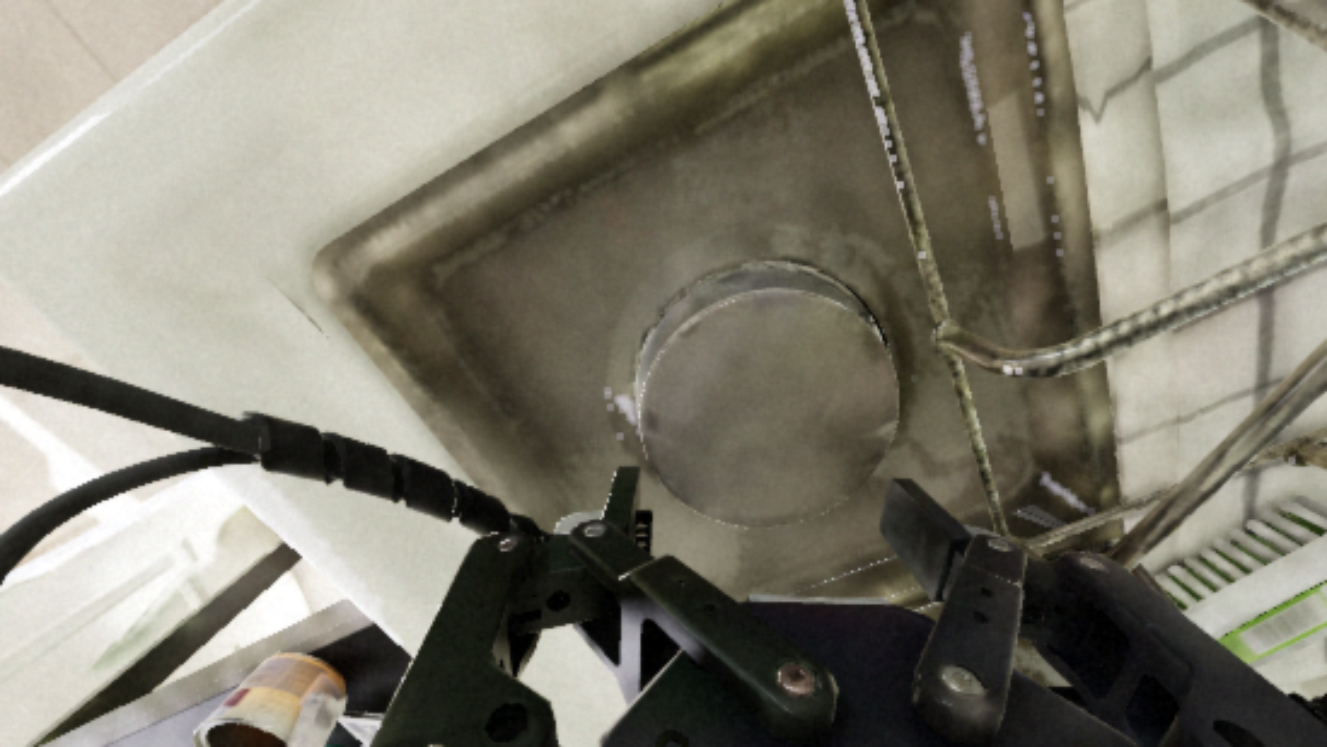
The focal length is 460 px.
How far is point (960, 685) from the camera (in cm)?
6.9
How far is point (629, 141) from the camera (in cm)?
13.9
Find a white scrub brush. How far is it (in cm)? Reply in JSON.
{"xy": [1287, 566], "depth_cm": 16.4}
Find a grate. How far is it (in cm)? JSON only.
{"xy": [1241, 450], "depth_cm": 12.1}
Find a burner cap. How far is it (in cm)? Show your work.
Pixel: (740, 438)
Opposite edges: (641, 407), (898, 407)
Size in the image = 898 - 641 = 257 px
True size ~ 8.5 cm
Depth = focal length * true size / size in the image = 460 * 8.5 / 257 = 15.2 cm
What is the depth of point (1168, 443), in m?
0.167
